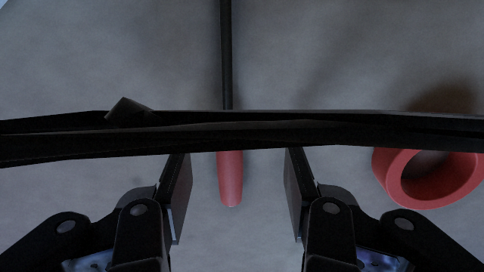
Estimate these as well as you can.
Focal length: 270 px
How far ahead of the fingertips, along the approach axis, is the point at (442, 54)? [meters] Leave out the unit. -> 0.017
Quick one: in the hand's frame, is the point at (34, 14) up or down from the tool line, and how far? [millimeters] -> up: 62
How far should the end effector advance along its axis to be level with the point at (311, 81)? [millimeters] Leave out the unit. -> 16
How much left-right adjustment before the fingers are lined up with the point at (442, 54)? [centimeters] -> right: 9.1
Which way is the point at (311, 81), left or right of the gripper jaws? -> right
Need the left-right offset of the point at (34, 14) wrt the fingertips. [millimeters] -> left: 83
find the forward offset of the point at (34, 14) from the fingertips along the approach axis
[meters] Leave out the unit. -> 0.015
